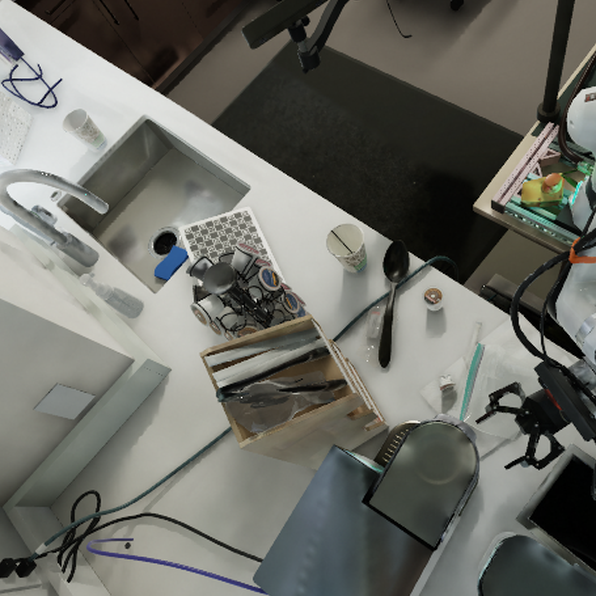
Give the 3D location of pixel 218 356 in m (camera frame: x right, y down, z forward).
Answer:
(-0.123, 0.094, 0.799)

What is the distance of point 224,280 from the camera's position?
3.040ft

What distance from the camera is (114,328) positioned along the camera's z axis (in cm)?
127.3

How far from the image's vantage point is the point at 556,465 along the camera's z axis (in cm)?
92.1

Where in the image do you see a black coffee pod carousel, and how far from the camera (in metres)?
(216,282), 0.931 metres

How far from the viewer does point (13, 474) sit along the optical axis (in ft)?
3.75

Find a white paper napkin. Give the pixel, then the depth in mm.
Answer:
[430,392], 1055 mm

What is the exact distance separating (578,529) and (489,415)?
432mm

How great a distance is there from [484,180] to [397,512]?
6.014ft

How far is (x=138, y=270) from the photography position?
1.68m

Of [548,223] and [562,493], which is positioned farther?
[548,223]

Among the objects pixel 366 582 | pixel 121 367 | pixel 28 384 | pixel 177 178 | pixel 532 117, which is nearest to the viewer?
pixel 366 582

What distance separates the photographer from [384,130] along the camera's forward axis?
246.0 centimetres

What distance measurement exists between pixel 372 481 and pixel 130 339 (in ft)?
2.46

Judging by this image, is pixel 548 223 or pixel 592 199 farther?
pixel 548 223

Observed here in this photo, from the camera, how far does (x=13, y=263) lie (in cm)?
119.1

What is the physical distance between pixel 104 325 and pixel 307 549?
0.81 m

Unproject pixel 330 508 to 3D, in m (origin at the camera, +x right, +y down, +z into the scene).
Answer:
(0.049, 0.309, 0.721)

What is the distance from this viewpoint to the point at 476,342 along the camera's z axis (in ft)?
3.49
